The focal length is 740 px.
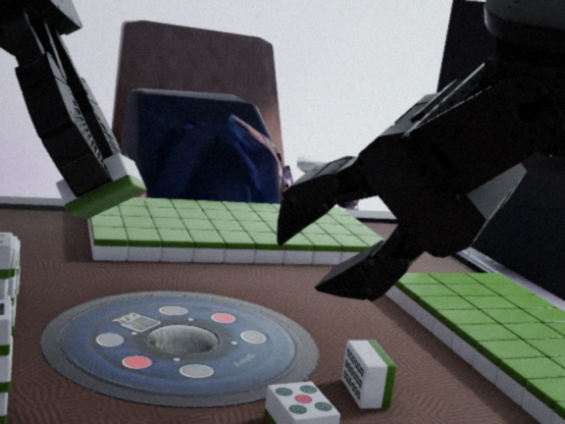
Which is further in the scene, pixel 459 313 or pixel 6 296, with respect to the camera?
pixel 459 313

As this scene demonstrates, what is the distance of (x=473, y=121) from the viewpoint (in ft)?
1.104

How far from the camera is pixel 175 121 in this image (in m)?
1.830

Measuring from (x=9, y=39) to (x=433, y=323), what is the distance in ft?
1.501

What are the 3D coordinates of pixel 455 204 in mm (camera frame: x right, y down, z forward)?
(95, -4, 401)

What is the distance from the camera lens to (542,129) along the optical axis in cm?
31.4

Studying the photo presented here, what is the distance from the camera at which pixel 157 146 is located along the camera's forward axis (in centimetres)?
176.5

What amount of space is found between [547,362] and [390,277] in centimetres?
22.2

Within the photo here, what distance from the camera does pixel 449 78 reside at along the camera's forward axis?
1720 millimetres

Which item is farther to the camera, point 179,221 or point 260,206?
point 260,206

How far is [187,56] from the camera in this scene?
80.44 inches

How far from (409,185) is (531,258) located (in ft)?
4.187

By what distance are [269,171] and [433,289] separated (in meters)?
1.085

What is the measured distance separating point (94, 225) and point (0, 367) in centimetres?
40.5

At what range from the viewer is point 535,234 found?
1583mm

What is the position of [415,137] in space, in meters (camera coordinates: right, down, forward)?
(0.066, -0.037, 0.365)

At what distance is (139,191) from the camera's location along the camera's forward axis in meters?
0.539

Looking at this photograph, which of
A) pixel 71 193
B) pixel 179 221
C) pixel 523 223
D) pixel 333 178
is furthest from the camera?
pixel 523 223

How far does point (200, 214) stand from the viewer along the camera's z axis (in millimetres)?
974

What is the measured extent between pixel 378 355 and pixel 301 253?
329 millimetres

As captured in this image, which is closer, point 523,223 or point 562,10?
point 562,10

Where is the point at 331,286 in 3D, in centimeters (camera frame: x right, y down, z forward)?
(3.5, 5.4, 53.5)

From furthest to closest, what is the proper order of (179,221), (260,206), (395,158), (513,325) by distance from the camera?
(260,206) → (179,221) → (513,325) → (395,158)
